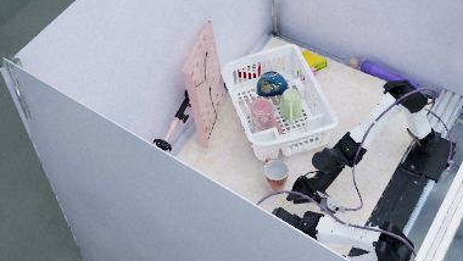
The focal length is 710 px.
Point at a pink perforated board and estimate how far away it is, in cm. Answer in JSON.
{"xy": [199, 105], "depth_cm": 242.2}
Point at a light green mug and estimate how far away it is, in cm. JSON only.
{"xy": [288, 109], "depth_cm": 260.7}
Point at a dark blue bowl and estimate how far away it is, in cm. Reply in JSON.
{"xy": [275, 82], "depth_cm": 266.0}
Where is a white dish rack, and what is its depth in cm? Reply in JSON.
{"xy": [317, 123], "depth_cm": 255.7}
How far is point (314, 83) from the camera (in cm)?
259.3
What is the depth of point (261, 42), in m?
2.962
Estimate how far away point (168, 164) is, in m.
1.482
